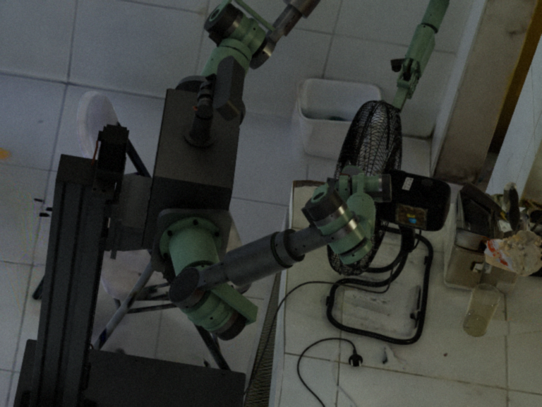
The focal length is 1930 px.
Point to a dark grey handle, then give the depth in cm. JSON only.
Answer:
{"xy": [514, 205], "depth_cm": 449.5}

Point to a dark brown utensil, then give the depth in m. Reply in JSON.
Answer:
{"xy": [470, 188], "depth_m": 4.626}

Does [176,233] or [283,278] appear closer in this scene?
[176,233]

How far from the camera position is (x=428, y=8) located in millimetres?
4618

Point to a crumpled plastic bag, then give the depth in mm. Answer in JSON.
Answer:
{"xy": [523, 249], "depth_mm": 4477}

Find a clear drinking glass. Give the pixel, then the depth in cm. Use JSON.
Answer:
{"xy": [478, 319], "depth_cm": 451.6}

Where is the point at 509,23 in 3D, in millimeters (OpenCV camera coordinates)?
(709, -533, 5733)

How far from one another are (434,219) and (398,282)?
317mm

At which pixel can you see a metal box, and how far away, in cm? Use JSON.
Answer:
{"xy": [466, 235], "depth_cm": 454.0}

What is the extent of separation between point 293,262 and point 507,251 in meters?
0.963

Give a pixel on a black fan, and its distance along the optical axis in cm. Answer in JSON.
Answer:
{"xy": [428, 208], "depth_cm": 436.1}

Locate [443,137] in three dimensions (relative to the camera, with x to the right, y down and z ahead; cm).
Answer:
(54.3, -20.8, 607.8)

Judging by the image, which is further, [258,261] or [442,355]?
[442,355]

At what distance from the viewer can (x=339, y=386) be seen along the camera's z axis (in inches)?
172.96

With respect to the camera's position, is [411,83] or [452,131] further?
[452,131]

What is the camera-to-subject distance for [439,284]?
4.665 m

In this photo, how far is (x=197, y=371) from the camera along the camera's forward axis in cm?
502.5

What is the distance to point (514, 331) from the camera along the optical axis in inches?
181.07

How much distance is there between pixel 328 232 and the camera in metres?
3.571

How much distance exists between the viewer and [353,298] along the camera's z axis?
4588 mm

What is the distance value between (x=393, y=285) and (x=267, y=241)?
40.63 inches

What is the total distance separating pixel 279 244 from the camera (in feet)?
11.940

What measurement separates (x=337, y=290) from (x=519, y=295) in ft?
1.482
